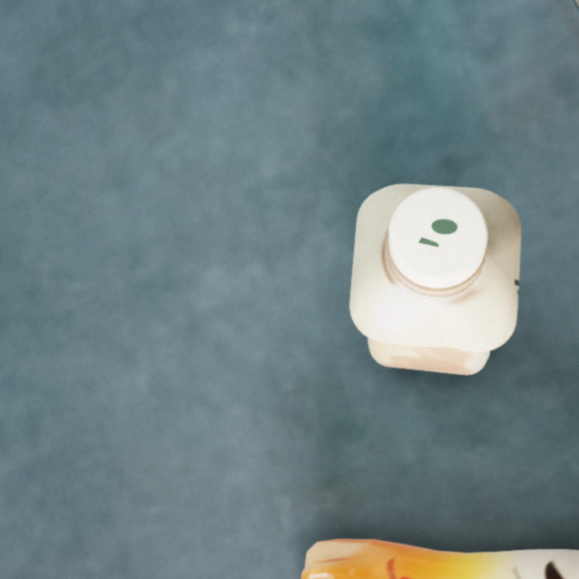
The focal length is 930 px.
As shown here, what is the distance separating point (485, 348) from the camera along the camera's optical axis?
13.88 inches

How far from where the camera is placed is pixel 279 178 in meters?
0.54

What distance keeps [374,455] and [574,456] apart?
0.10 m

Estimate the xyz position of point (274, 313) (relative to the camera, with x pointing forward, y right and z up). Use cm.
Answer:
(52.4, -0.9, -1.3)

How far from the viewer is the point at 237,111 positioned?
0.55m

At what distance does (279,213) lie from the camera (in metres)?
0.53

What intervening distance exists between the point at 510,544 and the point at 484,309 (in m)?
0.20

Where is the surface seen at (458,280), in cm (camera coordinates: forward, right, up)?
(30.9, 5.4, 0.3)

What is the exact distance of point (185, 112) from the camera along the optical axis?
1.803 ft

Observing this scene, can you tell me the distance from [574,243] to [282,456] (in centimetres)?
19.1

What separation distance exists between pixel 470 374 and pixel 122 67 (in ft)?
0.90

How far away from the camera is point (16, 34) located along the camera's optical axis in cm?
57.3

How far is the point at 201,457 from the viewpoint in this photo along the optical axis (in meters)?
0.52

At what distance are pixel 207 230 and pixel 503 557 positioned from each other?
0.749 feet

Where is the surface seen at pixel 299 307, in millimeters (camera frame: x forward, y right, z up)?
(523, 5, -9)

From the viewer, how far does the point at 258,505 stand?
20.04 inches

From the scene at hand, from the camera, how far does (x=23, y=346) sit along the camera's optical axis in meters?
0.54

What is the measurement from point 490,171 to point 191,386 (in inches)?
7.97
